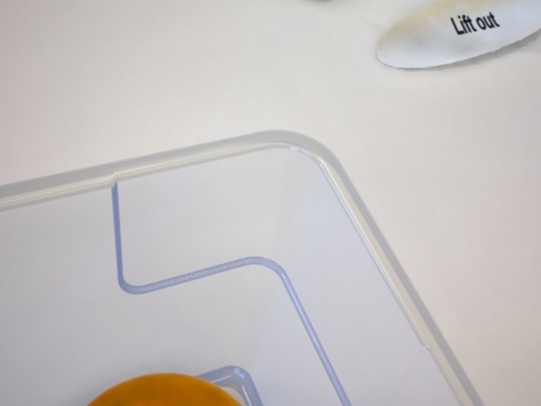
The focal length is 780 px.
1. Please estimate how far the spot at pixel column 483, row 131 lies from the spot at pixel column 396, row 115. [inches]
2.0
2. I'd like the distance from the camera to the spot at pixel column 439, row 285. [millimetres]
362
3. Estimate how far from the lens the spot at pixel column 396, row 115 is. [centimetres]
43.1
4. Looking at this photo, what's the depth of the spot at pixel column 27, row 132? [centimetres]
38.7
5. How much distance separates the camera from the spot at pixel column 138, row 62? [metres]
0.429
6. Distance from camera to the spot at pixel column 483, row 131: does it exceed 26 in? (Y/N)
N.
